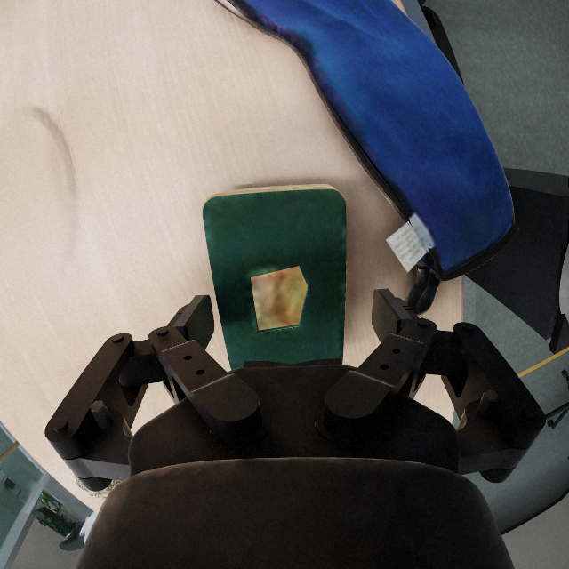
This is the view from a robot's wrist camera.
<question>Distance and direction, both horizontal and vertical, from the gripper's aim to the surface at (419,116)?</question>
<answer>right 68 mm, up 105 mm</answer>
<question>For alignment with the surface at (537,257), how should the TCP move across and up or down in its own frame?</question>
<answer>right 235 mm, up 19 mm</answer>
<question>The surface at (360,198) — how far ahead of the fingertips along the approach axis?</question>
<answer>about 24 mm</answer>
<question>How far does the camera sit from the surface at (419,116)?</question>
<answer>about 124 mm</answer>
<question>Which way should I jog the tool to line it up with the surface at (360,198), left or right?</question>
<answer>right</answer>
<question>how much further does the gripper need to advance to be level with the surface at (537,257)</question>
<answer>about 57 mm</answer>
